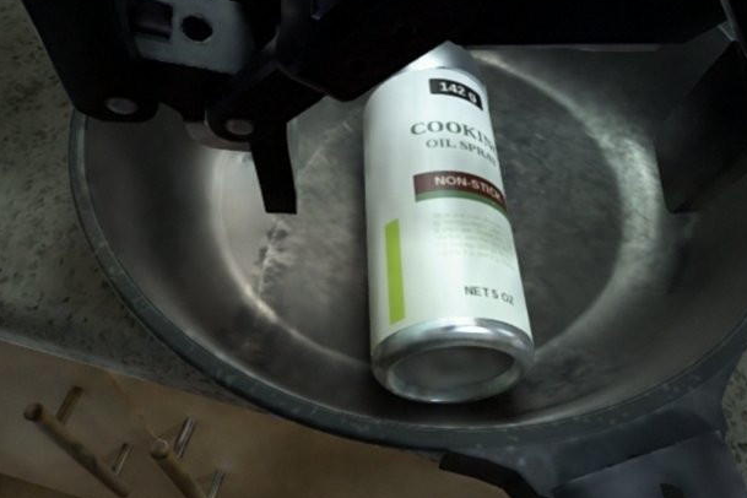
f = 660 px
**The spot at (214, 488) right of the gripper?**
No

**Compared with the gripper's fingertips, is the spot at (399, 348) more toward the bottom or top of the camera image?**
Bottom

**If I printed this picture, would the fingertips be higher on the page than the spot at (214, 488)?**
Yes

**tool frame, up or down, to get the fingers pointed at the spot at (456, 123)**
Up

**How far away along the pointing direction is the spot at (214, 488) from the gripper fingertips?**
41.5 centimetres

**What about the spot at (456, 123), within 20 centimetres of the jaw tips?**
Yes

